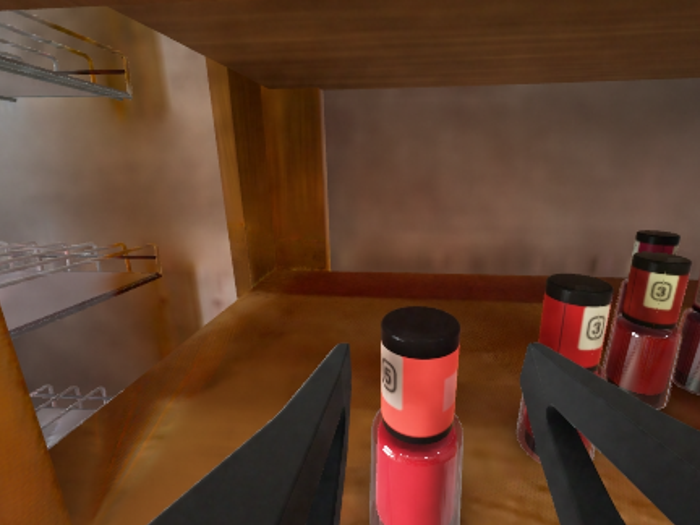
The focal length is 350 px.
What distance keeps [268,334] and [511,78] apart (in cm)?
31.0

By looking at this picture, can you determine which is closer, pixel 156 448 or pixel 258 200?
pixel 156 448

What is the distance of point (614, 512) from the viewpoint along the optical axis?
0.206ft

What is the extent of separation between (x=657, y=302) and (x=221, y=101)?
1.087 ft

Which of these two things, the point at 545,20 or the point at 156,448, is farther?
the point at 545,20

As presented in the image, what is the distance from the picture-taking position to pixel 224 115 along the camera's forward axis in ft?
1.007

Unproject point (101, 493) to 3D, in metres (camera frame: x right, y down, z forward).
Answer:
(-0.089, 0.084, 0.138)

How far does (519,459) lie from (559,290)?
7.3 cm

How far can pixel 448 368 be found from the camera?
3.49 inches

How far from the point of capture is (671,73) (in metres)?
0.285

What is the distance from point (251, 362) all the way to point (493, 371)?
0.470 ft

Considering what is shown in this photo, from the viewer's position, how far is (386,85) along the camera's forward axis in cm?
34.2

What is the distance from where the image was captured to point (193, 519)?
3.8 cm

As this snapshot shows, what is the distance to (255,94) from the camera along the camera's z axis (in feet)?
1.132

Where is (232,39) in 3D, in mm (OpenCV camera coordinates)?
(-72, -141, 227)

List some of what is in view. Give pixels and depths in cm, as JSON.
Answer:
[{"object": "red nail polish bottle", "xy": [433, 485], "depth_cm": 9.3}]

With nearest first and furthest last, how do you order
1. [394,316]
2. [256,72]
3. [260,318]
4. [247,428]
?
[394,316], [247,428], [260,318], [256,72]

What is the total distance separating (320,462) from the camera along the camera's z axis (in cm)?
5.4
